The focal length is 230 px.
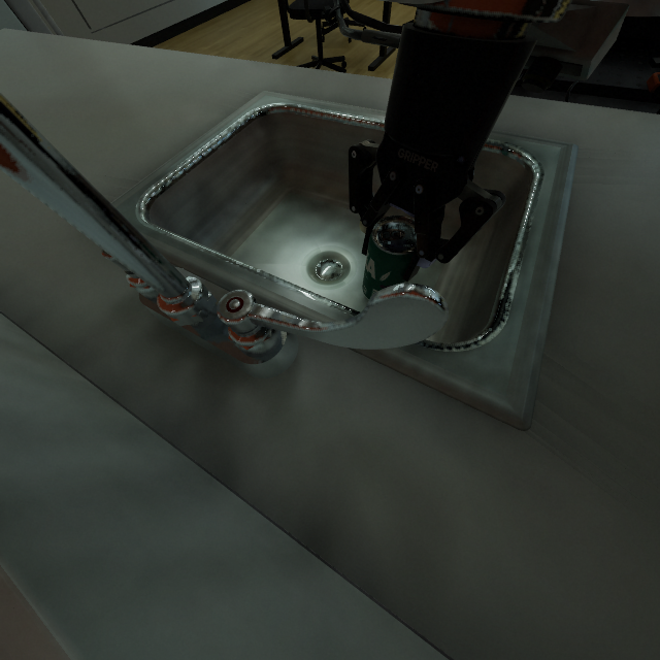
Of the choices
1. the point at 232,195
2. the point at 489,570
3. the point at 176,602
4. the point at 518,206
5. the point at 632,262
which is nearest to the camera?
the point at 176,602

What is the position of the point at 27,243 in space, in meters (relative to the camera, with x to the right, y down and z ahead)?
(-0.351, -0.100, 0.262)

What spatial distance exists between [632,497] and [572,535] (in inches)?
1.75

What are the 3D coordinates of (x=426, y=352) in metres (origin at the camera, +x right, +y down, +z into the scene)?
(0.075, 0.017, 0.174)

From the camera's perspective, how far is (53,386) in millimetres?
144

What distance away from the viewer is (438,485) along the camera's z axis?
0.456 ft

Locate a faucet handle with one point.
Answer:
[381,320]

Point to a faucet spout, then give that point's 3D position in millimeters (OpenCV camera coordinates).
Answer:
(18, 153), at (-99, -56, 71)

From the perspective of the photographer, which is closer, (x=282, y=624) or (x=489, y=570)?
(x=282, y=624)

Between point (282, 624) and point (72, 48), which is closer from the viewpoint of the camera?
point (282, 624)

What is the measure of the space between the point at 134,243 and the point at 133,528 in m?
0.119

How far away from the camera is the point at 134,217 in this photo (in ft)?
0.879

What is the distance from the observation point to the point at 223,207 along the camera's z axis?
38.4cm

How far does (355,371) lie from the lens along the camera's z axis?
0.567 feet

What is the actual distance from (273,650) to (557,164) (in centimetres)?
44.7

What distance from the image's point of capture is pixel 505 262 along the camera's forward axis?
21.7 cm

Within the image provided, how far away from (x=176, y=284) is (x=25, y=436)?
0.295 ft

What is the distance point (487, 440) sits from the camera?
14.8 cm

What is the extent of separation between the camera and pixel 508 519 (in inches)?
5.12
